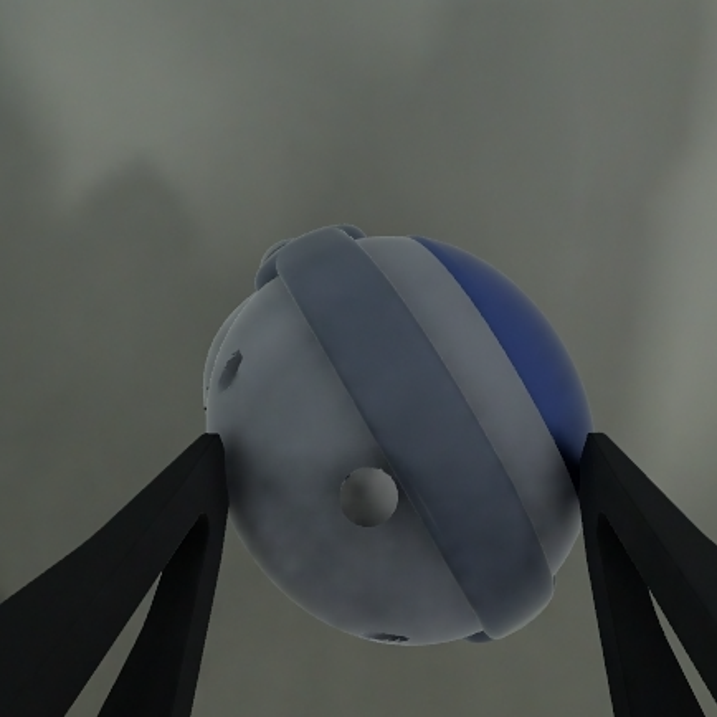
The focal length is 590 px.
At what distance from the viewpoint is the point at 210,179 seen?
294mm

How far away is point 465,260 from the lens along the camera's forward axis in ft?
0.407

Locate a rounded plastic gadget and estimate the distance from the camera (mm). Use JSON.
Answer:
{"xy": [336, 441], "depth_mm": 105}

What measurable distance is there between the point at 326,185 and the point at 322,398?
0.204 m

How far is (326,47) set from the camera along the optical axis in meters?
0.289

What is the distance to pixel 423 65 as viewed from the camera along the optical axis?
0.285 meters

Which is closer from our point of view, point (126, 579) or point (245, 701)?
point (126, 579)

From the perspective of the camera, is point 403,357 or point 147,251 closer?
point 403,357

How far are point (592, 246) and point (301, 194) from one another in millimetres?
145

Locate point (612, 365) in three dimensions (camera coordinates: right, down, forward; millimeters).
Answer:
(126, 4, 279)

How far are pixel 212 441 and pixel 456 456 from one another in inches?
1.82

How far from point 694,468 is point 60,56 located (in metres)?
0.369

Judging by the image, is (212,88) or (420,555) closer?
(420,555)

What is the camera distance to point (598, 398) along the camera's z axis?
27.9cm

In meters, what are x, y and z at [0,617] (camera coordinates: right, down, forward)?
(-0.042, 0.031, 0.074)

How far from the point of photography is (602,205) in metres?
0.278

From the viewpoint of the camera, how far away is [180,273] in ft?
0.969

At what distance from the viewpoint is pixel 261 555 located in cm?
12.1
